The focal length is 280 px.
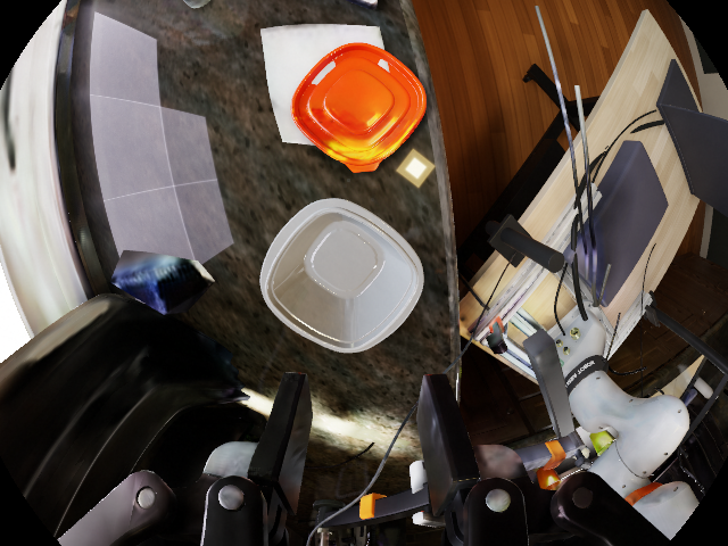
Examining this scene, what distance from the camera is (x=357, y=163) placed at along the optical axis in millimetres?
331

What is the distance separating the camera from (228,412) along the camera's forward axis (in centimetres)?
48.8

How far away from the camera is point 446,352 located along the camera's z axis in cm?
45.4

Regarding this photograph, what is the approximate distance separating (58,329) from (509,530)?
47.8cm

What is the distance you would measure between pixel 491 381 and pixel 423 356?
0.626 metres

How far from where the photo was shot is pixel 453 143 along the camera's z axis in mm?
1158

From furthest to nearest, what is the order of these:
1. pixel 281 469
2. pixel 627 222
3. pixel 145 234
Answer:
pixel 627 222 > pixel 145 234 > pixel 281 469

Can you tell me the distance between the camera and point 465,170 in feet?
3.943

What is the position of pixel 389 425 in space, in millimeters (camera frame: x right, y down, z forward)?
(53, 317, 522)

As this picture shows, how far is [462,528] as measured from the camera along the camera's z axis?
0.038 m

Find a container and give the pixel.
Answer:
(328, 276)

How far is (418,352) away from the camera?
451 millimetres

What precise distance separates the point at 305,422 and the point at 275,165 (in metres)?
0.343

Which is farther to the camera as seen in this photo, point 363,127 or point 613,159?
point 613,159

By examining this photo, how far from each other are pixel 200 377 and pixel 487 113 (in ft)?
4.803

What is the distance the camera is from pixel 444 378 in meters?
0.075

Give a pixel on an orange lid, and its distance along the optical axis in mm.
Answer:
[373,104], 306 mm

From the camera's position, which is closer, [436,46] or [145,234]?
[145,234]

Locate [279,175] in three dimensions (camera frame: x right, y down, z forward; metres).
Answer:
(-0.113, -0.130, 0.347)

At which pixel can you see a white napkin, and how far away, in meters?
(282, 74), 0.294 meters
